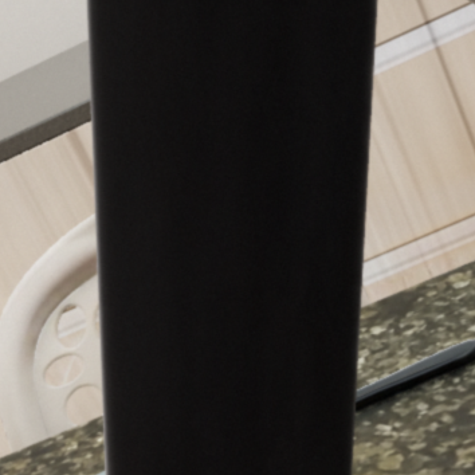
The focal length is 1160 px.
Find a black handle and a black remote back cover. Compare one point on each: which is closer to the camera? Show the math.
Black handle: at (446, 362), depth ≈ 72.7 cm
Black remote back cover: at (251, 181), depth ≈ 15.4 cm
Compare the depths: 15.4 < 72.7
Answer: black remote back cover
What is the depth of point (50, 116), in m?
1.548
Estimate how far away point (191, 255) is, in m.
0.159
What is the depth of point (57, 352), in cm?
114.3
